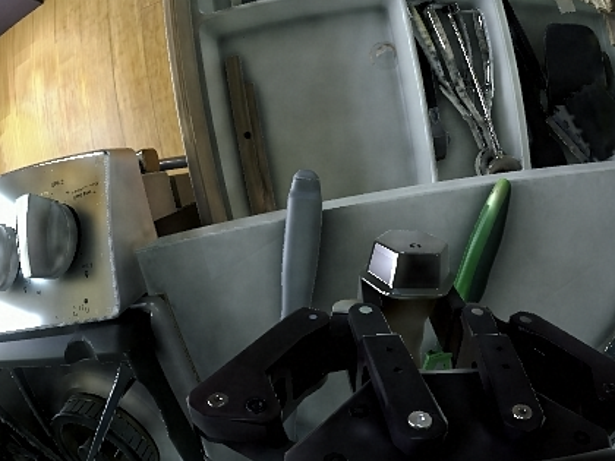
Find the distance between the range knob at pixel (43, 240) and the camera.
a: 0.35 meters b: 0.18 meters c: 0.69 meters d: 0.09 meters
b
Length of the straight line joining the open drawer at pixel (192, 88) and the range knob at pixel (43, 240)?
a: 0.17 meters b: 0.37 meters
a
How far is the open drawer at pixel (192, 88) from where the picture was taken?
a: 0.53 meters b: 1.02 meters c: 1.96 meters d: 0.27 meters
d
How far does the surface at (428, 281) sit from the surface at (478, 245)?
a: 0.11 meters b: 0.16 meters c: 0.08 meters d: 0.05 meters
c
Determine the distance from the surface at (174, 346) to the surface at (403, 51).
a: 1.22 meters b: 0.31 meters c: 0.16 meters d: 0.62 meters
b
